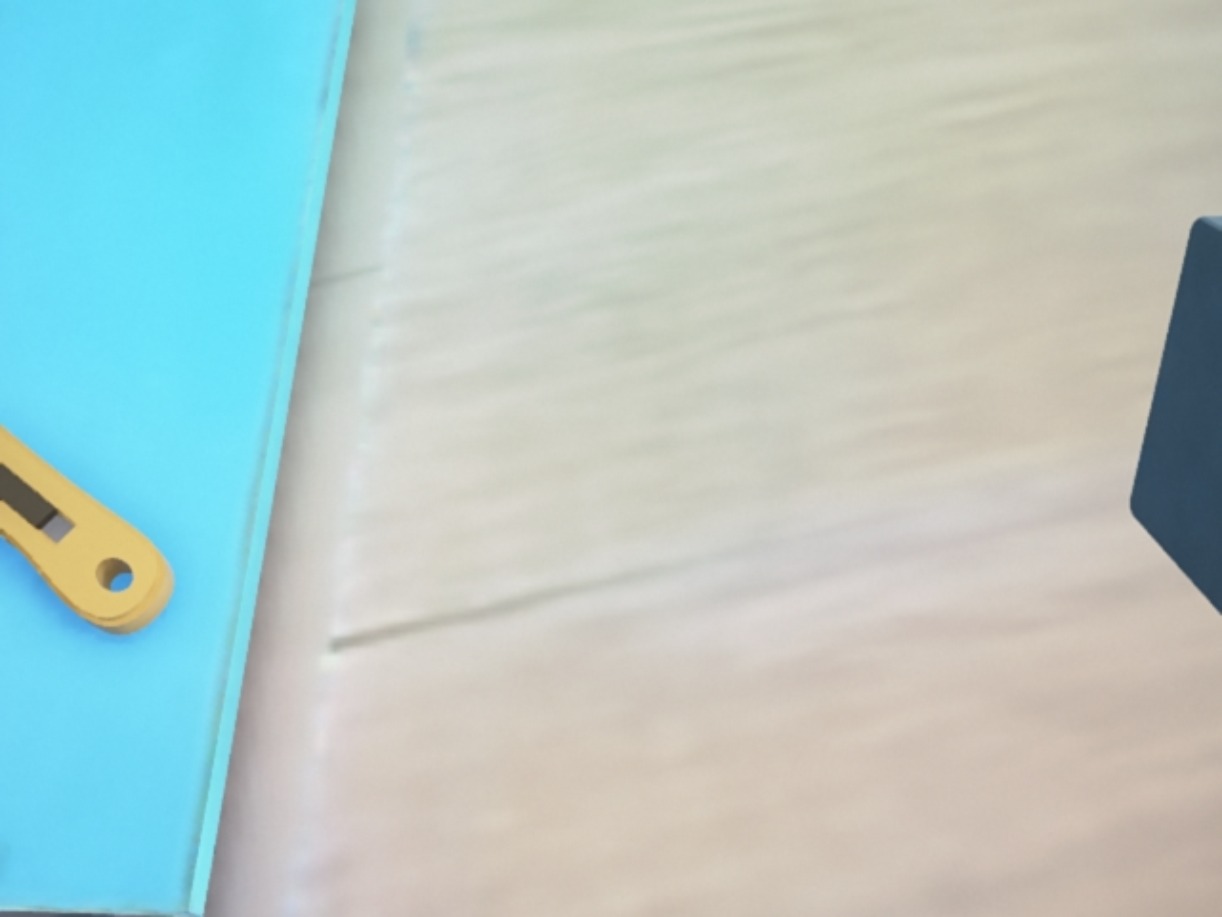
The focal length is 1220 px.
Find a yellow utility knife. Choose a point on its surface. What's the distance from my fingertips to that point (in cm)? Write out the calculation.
Where the fingertips would meet: pixel (549, 380), depth ≈ 8.4 cm
Yellow utility knife: pixel (37, 512), depth ≈ 27.2 cm
Ahead = object depth − fingertip depth = 27.2 − 8.4 = 18.8 cm
Right of the fingertips ≈ -12.4 cm
Down from the fingertips ≈ 1.8 cm
Distance = √(ahead² + right² + down²) = √(18.8² + (-12.4)² + 1.8²) = 22.6 cm
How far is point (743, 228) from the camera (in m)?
0.349
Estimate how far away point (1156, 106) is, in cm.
37.4
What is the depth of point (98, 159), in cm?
32.8
